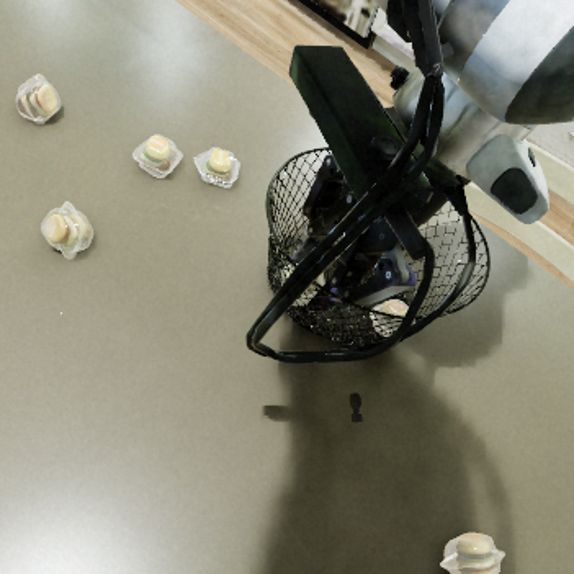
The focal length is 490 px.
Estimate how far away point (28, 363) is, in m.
0.368
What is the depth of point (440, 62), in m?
0.212
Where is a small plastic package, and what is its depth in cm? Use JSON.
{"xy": [36, 98], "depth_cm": 47.5}
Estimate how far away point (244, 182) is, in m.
0.538
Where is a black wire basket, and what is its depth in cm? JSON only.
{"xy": [270, 197], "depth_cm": 39.4}
